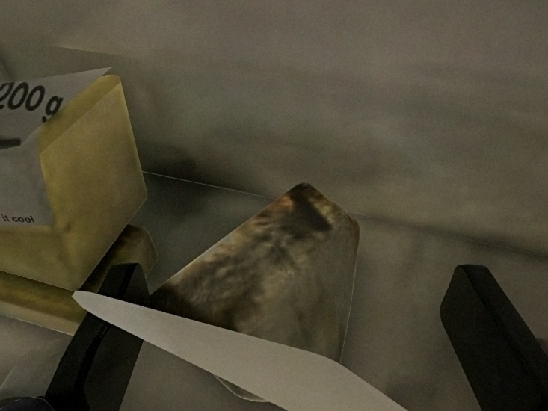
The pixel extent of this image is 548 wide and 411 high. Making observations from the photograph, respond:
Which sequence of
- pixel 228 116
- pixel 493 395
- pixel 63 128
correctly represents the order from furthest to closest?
pixel 228 116 > pixel 63 128 > pixel 493 395

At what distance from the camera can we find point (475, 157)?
12.6 centimetres

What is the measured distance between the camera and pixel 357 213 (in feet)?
0.535

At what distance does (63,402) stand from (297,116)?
109 mm

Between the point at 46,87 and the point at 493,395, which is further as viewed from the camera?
the point at 46,87

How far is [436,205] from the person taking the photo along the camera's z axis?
5.78 inches

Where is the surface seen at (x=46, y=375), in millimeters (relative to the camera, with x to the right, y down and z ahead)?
(-48, 36, 76)

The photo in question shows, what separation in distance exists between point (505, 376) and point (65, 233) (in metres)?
0.117

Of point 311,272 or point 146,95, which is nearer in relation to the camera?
point 311,272

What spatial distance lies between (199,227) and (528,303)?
0.433 ft

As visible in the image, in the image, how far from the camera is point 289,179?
0.160 metres

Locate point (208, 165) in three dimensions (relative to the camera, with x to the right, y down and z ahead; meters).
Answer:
(-0.031, -0.019, 0.168)

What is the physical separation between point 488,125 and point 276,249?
0.079m

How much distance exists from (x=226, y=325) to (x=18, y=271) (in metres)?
0.072

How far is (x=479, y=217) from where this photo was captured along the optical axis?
5.70 inches

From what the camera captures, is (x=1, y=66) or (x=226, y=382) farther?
(x=1, y=66)

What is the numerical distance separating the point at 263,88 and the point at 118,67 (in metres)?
0.059

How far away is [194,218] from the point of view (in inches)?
6.41

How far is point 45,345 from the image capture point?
8.2cm

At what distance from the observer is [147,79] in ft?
0.466

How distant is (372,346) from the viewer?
124 millimetres

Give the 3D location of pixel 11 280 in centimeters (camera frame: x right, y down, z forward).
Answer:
(-8.5, 2.4, 11.7)

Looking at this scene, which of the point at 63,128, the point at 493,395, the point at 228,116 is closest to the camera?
the point at 493,395
